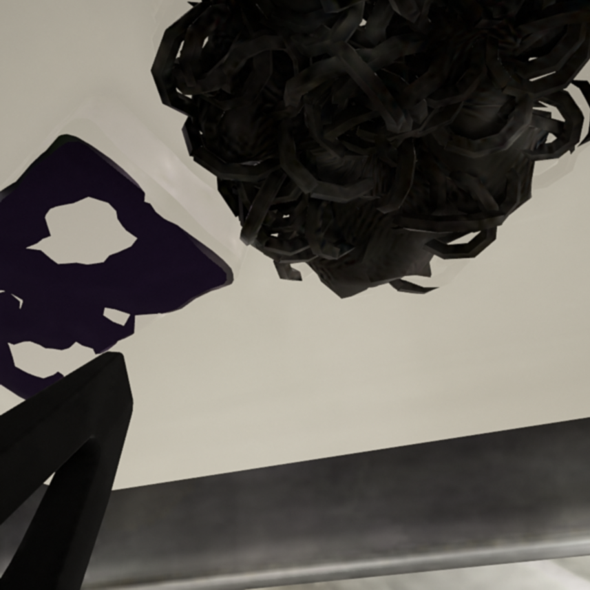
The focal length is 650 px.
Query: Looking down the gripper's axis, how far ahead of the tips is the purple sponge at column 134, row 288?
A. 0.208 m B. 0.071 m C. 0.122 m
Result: B. 0.071 m
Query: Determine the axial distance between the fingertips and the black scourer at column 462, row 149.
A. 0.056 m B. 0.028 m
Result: A. 0.056 m
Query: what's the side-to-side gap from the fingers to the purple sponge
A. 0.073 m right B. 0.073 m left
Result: B. 0.073 m left
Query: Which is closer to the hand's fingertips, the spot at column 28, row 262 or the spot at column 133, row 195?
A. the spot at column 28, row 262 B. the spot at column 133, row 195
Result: B. the spot at column 133, row 195
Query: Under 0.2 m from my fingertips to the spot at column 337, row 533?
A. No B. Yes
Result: B. Yes
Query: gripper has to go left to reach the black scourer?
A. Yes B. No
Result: B. No
